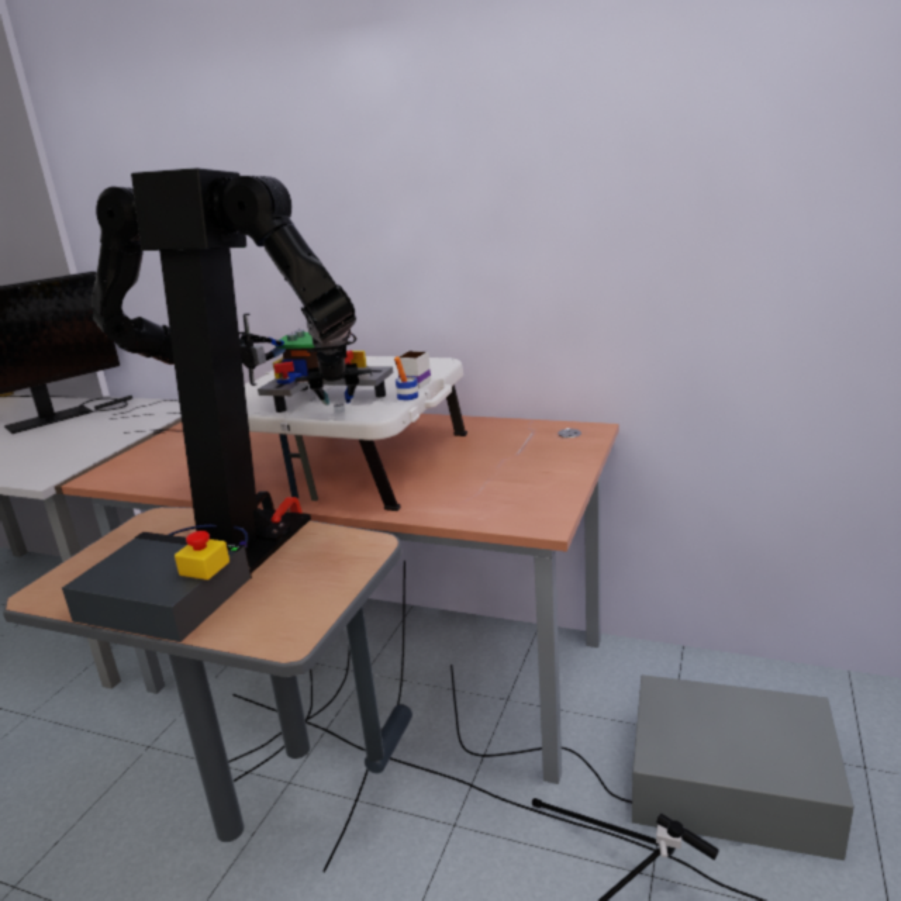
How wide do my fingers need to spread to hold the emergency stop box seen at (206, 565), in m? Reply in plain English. The emergency stop box seen at (206, 565): about 0.08 m.
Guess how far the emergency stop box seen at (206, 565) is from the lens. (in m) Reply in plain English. I'd estimate 1.30 m.
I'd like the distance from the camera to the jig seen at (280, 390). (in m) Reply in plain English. Somewhere near 1.71 m.
